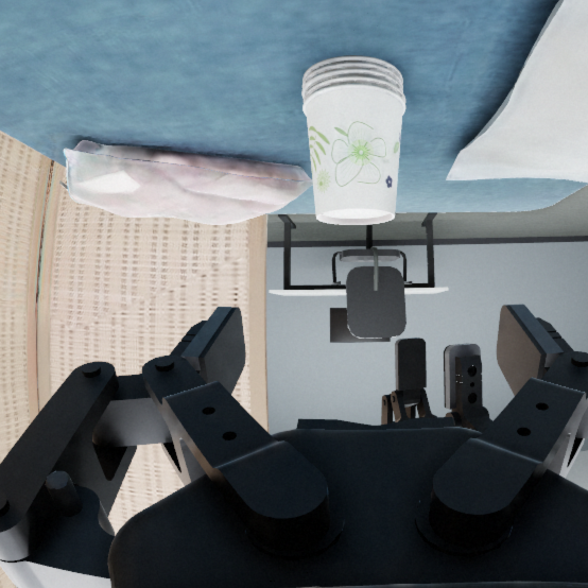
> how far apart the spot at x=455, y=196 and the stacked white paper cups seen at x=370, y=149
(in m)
0.407
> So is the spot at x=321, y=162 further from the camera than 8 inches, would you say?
yes
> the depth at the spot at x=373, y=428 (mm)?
86
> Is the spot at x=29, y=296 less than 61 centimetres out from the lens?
no
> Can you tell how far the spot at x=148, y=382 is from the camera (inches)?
4.0
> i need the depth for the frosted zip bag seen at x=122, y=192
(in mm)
454
